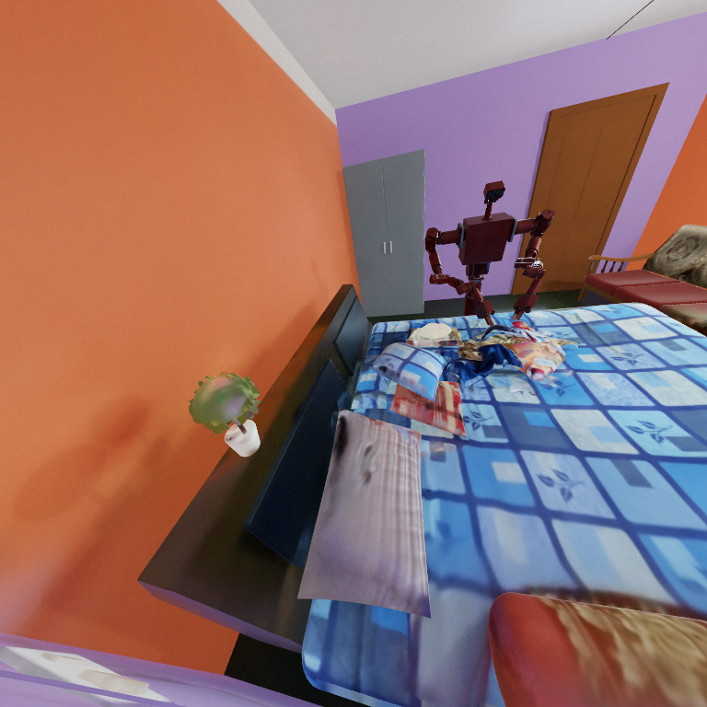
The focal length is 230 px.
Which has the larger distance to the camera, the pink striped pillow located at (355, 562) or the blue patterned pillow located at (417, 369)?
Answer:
The blue patterned pillow
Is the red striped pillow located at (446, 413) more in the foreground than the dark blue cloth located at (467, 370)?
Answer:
Yes
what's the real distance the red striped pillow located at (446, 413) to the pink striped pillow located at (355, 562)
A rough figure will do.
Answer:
65 cm
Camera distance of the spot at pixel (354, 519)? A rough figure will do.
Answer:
69 cm
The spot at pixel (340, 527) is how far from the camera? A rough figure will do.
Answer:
68 cm
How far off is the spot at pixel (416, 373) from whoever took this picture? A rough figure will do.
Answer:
111 cm
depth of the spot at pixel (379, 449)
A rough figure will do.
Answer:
87 cm
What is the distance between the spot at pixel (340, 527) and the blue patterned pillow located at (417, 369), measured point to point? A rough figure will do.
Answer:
72 cm
